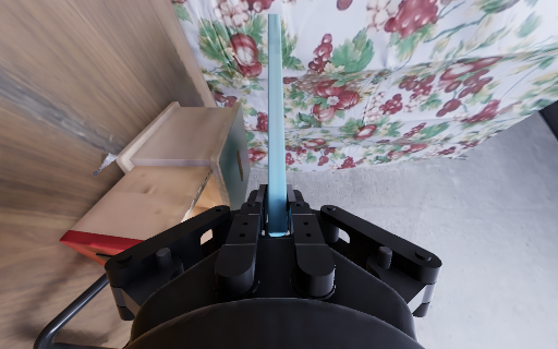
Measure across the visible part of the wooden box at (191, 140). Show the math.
Real size: about 16.6 cm
Edge pixels: (147, 125), (249, 160)
Apparent size = sqrt((249 - 147)^2 + (160 - 125)^2) = 108 px
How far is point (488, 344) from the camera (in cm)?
65.1
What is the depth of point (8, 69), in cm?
12.3
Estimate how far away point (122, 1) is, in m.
0.210
